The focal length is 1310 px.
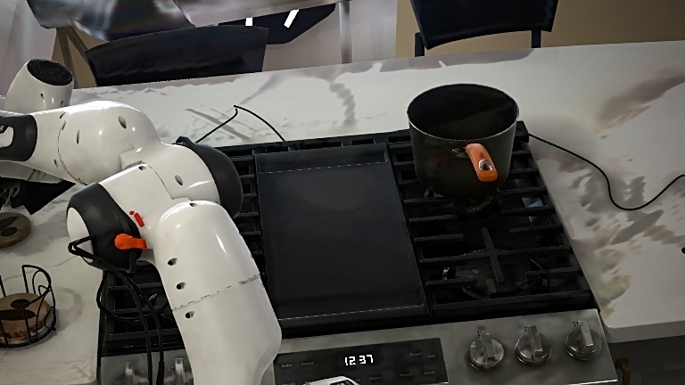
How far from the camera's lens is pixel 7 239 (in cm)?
223.6

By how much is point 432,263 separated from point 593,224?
31.1cm

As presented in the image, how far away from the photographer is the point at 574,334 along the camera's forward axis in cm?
195.7

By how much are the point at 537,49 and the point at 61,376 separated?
130.1 centimetres

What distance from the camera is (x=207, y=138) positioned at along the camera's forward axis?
2.513m

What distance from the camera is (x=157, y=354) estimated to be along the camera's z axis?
1963 mm

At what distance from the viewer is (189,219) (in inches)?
58.27

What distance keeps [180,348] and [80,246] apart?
47.9 cm

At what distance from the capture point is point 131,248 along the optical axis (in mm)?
1510

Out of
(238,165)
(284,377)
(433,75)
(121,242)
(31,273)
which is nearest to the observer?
(121,242)

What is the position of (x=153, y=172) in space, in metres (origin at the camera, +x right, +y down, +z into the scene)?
(-0.224, -0.024, 1.559)

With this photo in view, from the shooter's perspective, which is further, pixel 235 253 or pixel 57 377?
pixel 57 377

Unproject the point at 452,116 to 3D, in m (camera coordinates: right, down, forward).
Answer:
(0.196, -0.136, 2.340)

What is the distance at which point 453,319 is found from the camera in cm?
201.0

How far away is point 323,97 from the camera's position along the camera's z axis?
8.630 ft

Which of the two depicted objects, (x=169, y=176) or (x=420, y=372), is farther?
(x=420, y=372)

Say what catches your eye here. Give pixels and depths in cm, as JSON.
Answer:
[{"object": "range knob", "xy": [589, 347], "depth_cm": 192.0}, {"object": "large pot", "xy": [474, 136], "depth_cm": 235.5}, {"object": "griddle plate", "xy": [361, 266], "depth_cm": 210.0}, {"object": "black stove grate", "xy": [530, 172], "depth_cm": 231.0}]

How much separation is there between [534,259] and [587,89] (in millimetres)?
564
